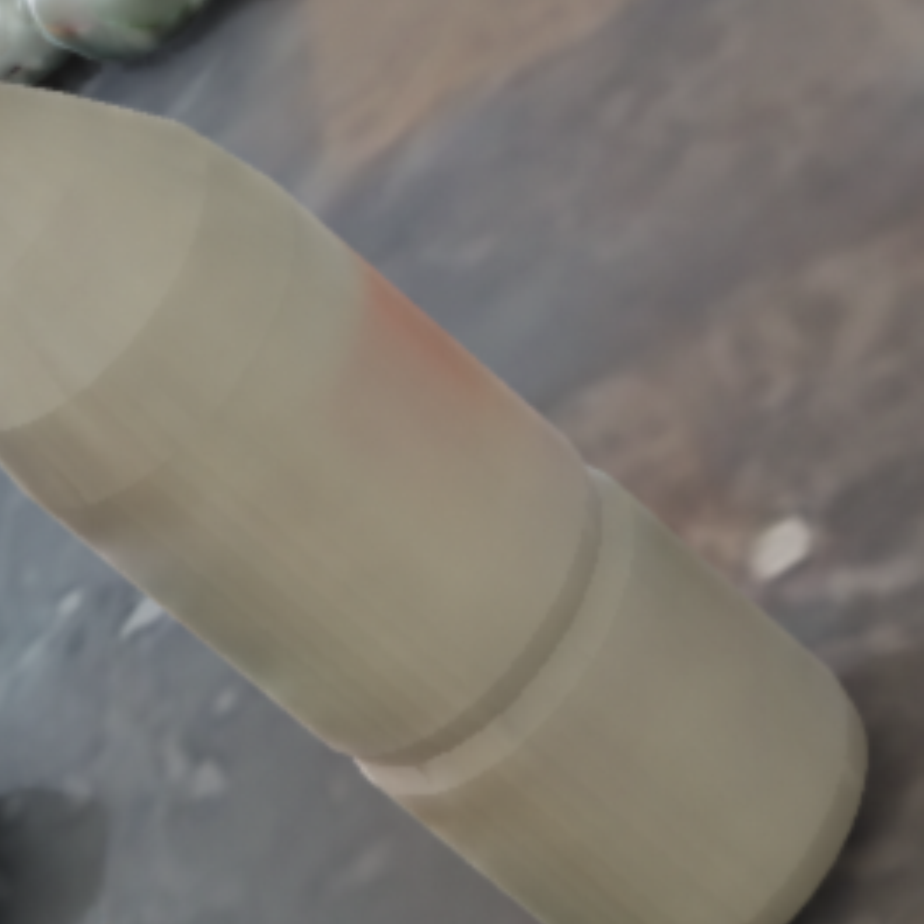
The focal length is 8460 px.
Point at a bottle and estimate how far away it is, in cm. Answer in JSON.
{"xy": [243, 456], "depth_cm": 130.1}
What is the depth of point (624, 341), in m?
1.507
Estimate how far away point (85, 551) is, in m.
1.599
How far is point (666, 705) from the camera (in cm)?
134.9
